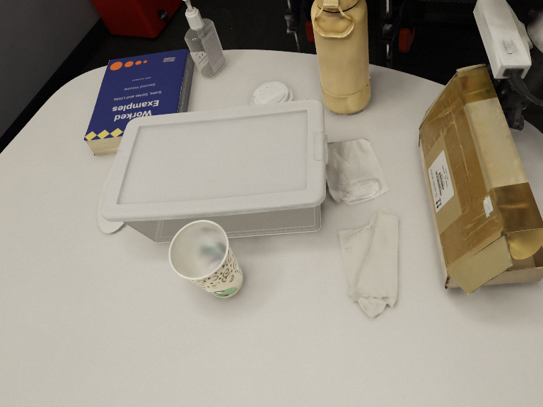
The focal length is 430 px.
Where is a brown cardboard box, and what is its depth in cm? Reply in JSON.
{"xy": [478, 251], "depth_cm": 50.2}
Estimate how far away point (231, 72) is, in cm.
94.2
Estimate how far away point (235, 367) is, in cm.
60.2
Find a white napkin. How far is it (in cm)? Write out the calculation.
Position in the image: (365, 251)
Edges: (343, 262), (397, 262)
Apparent size = 397 − 343 = 54 px
True size ≈ 8.1 cm
Distance from the camera = focal length × true size / apparent size = 430 × 8.1 / 54 = 64.5 cm
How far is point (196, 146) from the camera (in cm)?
67.7
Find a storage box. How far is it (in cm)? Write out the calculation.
Position in the image: (232, 148)
Edges: (110, 173), (328, 151)
Apparent size = √((328 − 110)² + (173 − 151)²) = 219 px
True size ≈ 33.9 cm
Distance from the camera = focal length × true size / apparent size = 430 × 33.9 / 219 = 66.6 cm
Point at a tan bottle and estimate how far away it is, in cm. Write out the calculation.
Position in the image: (340, 84)
Edges: (317, 58), (368, 56)
Apparent size = √((368 − 317)² + (58 − 56)²) = 51 px
True size ≈ 8.9 cm
Distance from the camera = focal length × true size / apparent size = 430 × 8.9 / 51 = 75.0 cm
